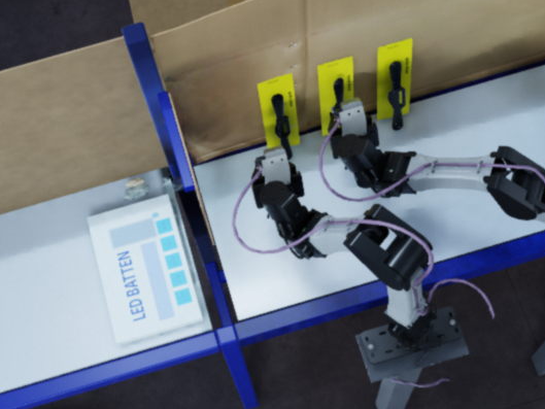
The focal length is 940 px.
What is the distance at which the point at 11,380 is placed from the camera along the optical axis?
1.96 m

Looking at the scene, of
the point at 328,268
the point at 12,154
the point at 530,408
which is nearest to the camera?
the point at 12,154

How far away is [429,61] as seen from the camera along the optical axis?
2.06 metres

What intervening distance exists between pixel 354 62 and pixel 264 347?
1055 millimetres

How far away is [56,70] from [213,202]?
21.49 inches

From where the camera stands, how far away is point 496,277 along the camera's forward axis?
2.77 m

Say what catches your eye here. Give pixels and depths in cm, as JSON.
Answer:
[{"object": "white carton", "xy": [135, 267], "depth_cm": 202.6}]

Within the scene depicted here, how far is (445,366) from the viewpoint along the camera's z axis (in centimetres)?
267.7

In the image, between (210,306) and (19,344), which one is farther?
(210,306)

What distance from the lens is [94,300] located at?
2.02 metres

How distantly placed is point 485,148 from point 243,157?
0.55m

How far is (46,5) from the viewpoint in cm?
322.8

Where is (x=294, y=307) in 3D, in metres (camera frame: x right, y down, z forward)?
(0.046, 0.221, 2.003)

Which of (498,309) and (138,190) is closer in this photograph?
(138,190)

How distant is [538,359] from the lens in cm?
260.1

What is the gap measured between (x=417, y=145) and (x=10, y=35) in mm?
1676

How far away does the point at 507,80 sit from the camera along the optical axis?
7.171 ft

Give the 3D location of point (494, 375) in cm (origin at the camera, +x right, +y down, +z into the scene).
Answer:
(62.7, 48.4, 266.0)
